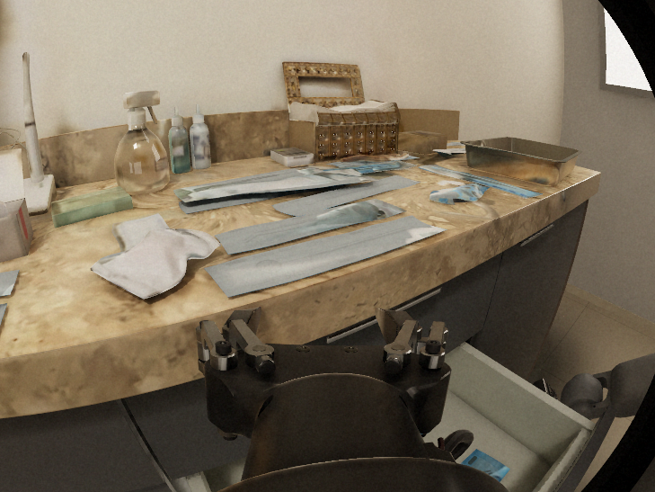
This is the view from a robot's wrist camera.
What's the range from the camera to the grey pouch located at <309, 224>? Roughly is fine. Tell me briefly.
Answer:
35 cm or so.
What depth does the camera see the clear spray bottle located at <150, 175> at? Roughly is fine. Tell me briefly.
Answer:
Approximately 45 cm.
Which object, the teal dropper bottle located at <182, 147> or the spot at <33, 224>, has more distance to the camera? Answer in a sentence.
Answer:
That would be the teal dropper bottle located at <182, 147>.
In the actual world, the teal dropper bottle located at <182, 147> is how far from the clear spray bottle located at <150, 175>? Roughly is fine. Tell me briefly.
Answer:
Roughly 14 cm in a straight line.
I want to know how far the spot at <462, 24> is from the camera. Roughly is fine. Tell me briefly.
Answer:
95 cm from the camera.
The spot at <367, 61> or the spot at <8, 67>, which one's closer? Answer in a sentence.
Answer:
The spot at <8, 67> is in front.
